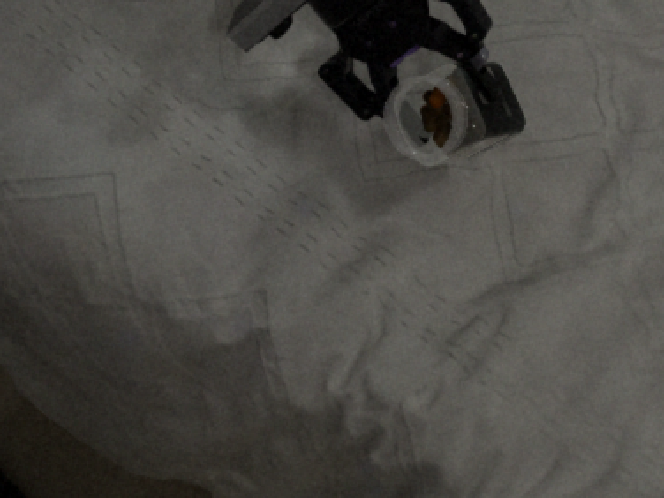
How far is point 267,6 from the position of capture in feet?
1.939

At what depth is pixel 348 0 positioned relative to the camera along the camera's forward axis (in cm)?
63.3

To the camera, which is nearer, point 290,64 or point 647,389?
point 647,389

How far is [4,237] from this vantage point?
0.789 m

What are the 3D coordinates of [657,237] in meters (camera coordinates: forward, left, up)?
(0.797, -0.303, 0.011)

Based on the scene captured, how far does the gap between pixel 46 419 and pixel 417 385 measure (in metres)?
0.825

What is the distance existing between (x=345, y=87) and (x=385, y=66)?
41 millimetres

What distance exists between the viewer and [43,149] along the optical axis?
0.746 meters

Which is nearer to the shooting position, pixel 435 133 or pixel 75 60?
pixel 435 133

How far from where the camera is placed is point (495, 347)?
2.435 ft

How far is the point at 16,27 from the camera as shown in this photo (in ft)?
2.556

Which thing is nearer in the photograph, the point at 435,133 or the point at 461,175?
the point at 435,133

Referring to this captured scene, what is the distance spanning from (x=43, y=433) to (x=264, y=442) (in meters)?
0.621

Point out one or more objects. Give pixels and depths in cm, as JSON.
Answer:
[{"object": "jar", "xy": [497, 128], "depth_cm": 66.3}]

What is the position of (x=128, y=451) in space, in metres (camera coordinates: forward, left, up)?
(1.017, 0.239, -0.237)

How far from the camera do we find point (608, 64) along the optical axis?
81.2 centimetres

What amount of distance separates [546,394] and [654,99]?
0.305 metres

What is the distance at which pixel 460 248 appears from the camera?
0.777 m
